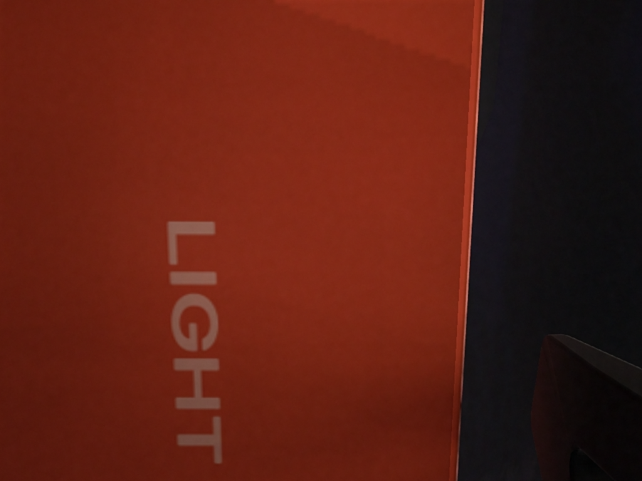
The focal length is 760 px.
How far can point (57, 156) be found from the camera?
7.8 centimetres

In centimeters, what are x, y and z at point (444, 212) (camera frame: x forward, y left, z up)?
(8.0, -1.3, 0.3)

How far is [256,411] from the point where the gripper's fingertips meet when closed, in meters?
0.014

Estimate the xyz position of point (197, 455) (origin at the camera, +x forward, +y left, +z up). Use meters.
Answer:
(0.087, 0.014, -0.025)

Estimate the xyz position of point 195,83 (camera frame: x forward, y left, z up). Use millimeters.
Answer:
(77, 13, 16)

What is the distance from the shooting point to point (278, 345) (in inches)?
3.29

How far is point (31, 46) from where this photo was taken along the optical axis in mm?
76

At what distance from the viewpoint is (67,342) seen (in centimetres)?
8.4

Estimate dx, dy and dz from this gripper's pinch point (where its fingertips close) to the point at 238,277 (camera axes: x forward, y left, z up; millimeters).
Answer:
(-17, -3, 15)

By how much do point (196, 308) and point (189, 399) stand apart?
0.036 feet

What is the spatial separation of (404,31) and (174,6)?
0.023 meters

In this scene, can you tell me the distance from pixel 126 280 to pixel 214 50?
0.086ft

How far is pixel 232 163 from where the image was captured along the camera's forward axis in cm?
7.9

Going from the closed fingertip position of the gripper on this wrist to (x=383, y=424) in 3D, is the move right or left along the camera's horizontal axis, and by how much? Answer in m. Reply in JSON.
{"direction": "right", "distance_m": 0.019}

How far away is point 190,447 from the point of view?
8.7cm

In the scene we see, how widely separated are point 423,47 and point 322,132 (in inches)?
0.52

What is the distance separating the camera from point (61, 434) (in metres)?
0.086

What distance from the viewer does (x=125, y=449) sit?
0.285ft

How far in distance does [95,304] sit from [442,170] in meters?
0.040

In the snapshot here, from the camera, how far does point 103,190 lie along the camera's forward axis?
0.079 meters

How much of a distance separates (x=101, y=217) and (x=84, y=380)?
0.74 inches
